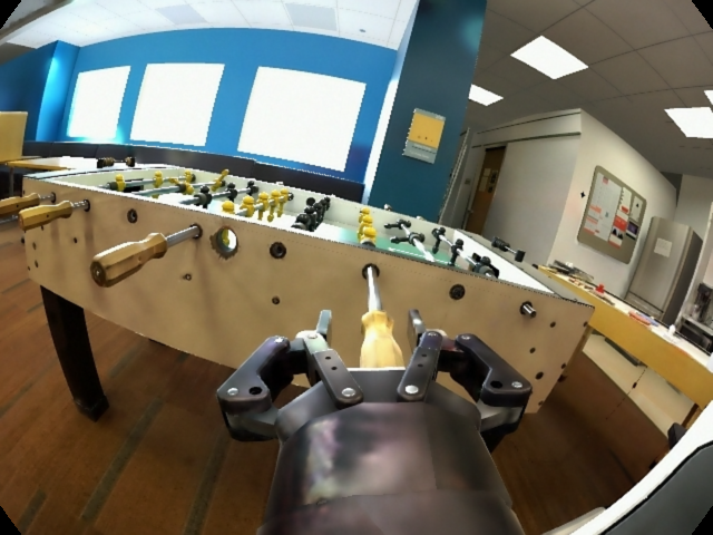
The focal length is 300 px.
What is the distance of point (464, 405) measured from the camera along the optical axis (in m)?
0.106

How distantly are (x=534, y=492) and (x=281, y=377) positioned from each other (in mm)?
1391

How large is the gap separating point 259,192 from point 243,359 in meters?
0.777

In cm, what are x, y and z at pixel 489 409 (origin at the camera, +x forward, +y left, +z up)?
(10.9, -5.8, -6.2)

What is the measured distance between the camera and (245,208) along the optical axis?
656 millimetres

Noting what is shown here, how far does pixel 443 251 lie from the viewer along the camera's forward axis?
117.3cm

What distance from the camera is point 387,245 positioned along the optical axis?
103.8 centimetres

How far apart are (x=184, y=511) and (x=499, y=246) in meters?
1.276

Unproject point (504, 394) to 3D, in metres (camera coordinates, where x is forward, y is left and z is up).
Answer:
(0.106, -0.063, -0.054)

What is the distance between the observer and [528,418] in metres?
1.334

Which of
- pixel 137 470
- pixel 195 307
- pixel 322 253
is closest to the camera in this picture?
pixel 322 253

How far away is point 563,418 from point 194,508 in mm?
1937

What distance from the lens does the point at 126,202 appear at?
1.386 feet

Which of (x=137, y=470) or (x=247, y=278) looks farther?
(x=137, y=470)

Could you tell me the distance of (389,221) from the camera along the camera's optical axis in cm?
114.0

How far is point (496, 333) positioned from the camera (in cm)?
49.5

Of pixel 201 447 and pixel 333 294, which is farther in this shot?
pixel 201 447
